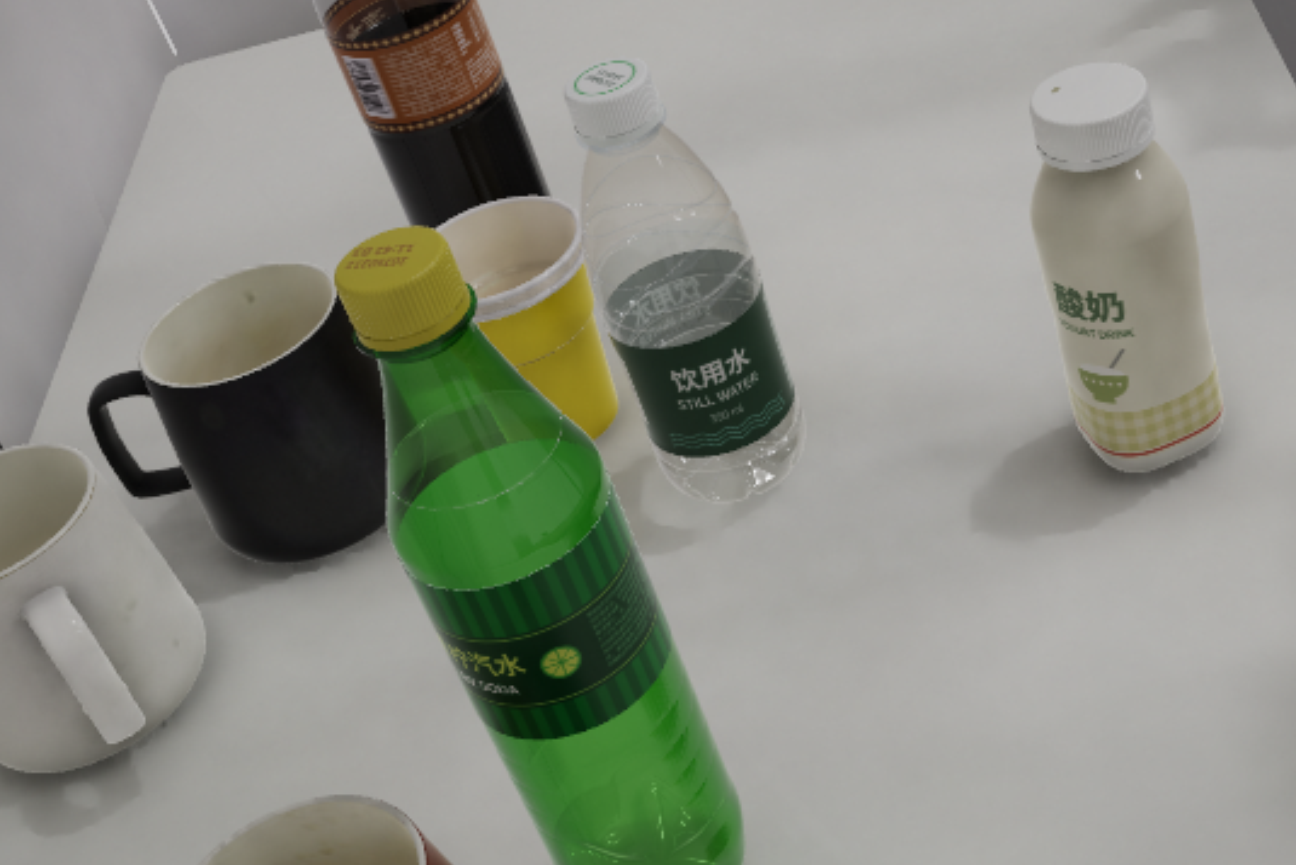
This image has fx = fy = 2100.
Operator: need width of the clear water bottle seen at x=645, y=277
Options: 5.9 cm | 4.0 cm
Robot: 5.9 cm
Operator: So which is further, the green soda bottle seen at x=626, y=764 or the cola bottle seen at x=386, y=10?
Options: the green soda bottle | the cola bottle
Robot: the cola bottle
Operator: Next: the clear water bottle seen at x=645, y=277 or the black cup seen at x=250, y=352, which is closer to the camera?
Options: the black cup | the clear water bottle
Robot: the clear water bottle
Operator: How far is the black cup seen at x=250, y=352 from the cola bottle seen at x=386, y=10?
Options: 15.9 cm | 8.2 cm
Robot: 15.9 cm
